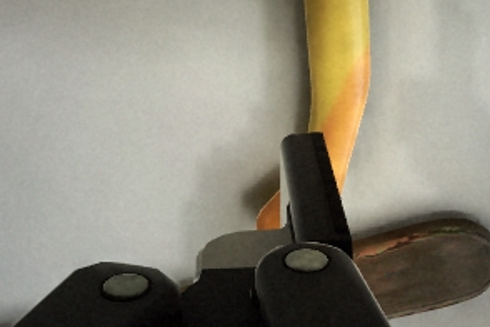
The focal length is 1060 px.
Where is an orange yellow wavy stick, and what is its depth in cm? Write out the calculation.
Position in the image: (345, 64)
Opposite edges: (306, 27), (369, 25)
Size in pixels = √((369 − 306)² + (27 − 25)²) = 63 px
Physical size ≈ 1.3 cm
Distance from the camera = focal length × physical size / size in pixels = 1060 × 1.3 / 63 = 21.9 cm
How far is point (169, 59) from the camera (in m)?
0.23
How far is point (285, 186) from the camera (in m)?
0.15
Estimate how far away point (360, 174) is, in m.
0.25
